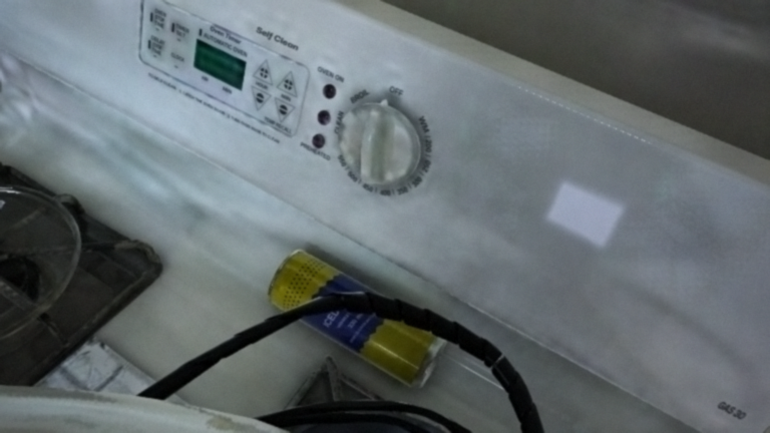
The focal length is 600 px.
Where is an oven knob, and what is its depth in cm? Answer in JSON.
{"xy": [391, 154], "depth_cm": 36.8}
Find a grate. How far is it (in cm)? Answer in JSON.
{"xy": [64, 345], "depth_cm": 47.7}
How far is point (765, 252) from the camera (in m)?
0.30
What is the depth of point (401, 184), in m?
0.39
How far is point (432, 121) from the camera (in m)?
0.36
